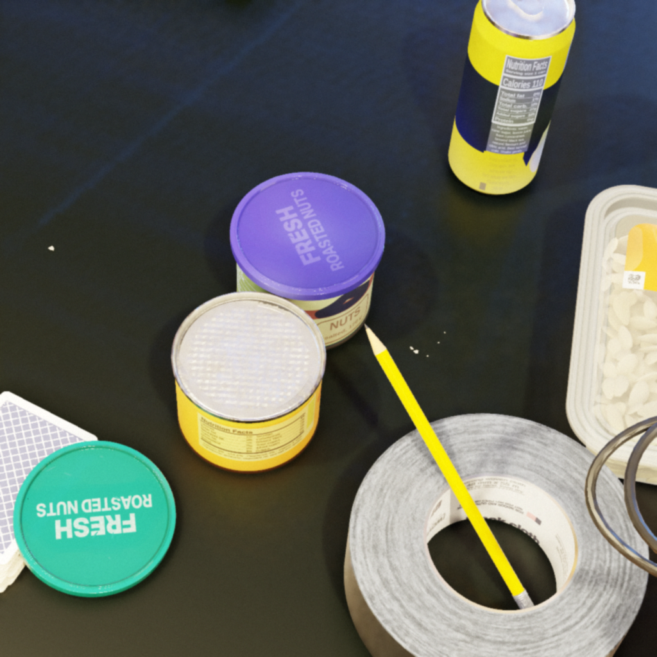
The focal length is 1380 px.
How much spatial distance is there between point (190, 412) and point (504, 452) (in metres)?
0.171

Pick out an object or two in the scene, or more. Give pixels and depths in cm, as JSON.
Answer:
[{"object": "green lid", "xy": [68, 535], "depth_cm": 74.0}, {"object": "tin can", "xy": [249, 340], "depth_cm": 76.3}, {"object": "yellow pencil", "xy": [510, 577], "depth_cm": 72.9}, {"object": "drink can", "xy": [514, 134], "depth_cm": 84.8}]

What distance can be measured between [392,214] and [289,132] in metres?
0.095

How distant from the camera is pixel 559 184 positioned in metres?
0.912

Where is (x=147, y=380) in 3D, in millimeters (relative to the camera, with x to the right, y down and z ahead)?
(-107, 30, 813)

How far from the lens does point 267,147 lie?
917 mm

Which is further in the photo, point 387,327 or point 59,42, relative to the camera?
point 59,42

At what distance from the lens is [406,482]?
72.8 cm

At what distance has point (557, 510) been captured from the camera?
72.7 cm

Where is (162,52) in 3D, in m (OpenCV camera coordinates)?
(-0.115, -0.192, 0.961)

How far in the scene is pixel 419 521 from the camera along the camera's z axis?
715 millimetres

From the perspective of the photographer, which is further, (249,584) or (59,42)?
(59,42)

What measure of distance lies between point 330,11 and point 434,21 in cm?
7.5

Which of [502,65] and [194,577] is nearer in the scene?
[194,577]

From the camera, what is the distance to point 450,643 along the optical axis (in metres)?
0.679

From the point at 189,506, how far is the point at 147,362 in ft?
0.323

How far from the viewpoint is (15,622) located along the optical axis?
28.58 inches

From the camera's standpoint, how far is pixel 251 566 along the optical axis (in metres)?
0.751
